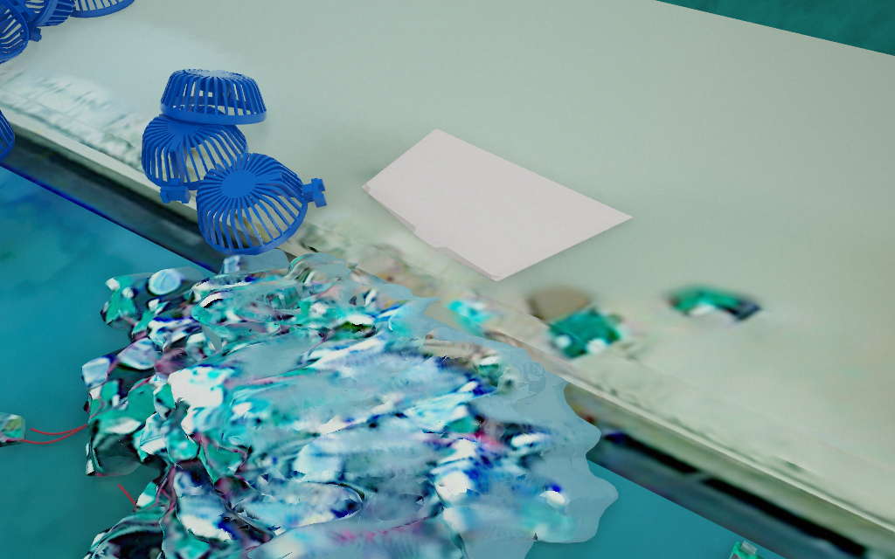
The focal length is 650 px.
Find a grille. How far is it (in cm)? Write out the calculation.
Position in the image: (211, 196)
Edges: (196, 203), (326, 203)
Span in pixels = 326 - 196 = 130 px
Actual span ≈ 9.4 cm
Depth = focal length * actual span / span in pixels = 650 * 9.4 / 130 = 47.0 cm
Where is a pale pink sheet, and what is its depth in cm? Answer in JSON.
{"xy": [480, 198], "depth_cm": 50.5}
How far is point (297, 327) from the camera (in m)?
0.409
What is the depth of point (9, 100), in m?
0.622
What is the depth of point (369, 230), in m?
0.493
